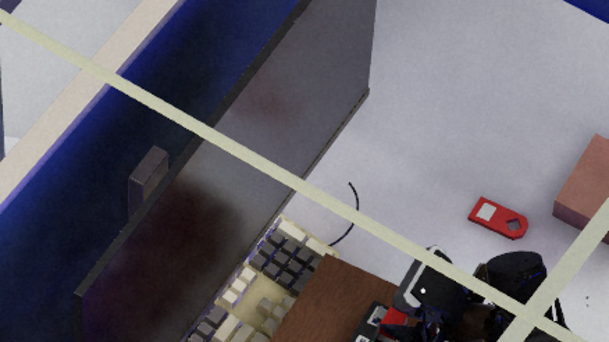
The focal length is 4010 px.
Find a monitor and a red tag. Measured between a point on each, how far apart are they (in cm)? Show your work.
Monitor: pixel (196, 239), depth ≈ 432.3 cm
Red tag: pixel (490, 220), depth ≈ 473.9 cm
Offset in the image plane ≈ 36.0 cm
Depth offset = 473.9 − 432.3 = 41.6 cm
Straight-line distance = √(offset in the image plane² + depth offset²) = √(36.0² + 41.6²) = 55.0 cm
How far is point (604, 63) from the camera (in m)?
4.873
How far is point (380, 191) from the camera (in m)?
4.773
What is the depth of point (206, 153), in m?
4.208
